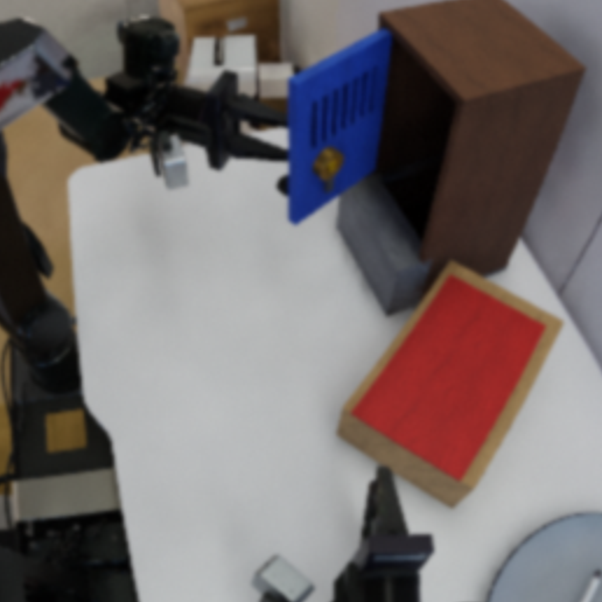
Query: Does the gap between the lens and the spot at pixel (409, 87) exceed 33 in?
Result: No
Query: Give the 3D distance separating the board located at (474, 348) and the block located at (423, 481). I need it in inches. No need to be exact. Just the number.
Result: 6
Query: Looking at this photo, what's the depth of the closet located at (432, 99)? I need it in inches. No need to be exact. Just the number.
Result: 26
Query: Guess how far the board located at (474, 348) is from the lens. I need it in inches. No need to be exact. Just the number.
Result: 24
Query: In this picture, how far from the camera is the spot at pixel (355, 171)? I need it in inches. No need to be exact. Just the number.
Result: 26
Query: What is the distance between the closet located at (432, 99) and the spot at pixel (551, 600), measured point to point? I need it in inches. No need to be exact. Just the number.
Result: 22
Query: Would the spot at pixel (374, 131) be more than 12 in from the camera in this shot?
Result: Yes
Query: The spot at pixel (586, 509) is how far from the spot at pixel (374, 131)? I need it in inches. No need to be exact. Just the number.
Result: 19
